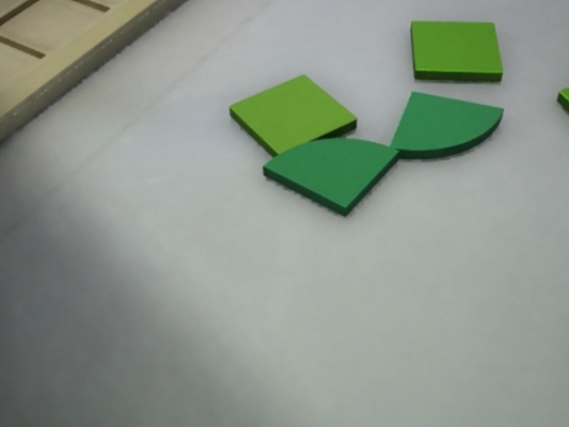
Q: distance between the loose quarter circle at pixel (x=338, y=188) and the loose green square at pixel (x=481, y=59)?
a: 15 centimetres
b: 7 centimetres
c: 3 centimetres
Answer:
b
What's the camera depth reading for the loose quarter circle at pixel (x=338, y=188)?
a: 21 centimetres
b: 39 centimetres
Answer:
a
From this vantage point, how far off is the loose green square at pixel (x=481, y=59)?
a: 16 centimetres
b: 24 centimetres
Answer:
b
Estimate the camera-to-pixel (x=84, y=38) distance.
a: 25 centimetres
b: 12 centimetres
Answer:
a
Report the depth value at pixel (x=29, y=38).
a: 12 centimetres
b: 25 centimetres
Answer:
b
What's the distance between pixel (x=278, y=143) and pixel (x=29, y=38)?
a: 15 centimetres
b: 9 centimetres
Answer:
b
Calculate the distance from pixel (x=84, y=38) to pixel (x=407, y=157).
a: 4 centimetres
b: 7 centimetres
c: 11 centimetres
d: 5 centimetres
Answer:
c
